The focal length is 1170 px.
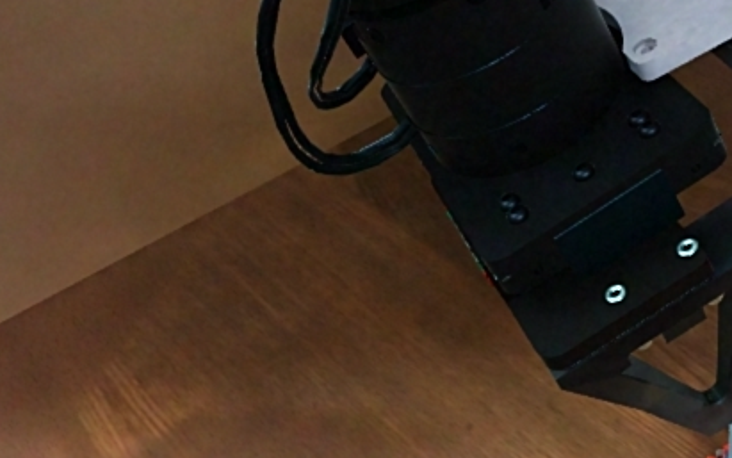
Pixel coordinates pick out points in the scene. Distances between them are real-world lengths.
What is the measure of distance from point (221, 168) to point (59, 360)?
0.524ft

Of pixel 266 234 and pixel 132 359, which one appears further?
pixel 266 234

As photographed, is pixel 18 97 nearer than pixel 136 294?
Yes

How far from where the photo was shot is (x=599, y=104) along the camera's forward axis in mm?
292

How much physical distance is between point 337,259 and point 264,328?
0.065m

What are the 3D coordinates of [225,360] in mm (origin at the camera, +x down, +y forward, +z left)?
(71, 641, 76)

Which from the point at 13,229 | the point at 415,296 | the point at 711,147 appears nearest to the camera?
the point at 711,147

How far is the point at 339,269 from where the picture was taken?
0.683m

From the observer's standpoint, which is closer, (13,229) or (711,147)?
(711,147)

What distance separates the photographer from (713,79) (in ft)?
2.483

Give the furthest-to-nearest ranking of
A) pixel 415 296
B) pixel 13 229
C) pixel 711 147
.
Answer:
pixel 13 229
pixel 415 296
pixel 711 147

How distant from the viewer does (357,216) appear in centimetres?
72.1

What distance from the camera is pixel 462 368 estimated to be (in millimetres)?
595

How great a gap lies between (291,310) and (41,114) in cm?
17.9

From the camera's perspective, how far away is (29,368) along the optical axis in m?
0.674

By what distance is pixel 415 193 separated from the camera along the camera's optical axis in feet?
2.387

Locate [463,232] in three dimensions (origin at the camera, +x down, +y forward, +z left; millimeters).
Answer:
(1, 300, -25)

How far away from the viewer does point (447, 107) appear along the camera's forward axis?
287 mm

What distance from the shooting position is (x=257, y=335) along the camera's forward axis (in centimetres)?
65.1

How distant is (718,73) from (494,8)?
53.6cm

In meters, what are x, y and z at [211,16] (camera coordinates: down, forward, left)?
(-0.126, 0.699, 0.092)

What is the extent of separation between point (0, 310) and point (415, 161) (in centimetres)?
27.0

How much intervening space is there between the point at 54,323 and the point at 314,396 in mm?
189
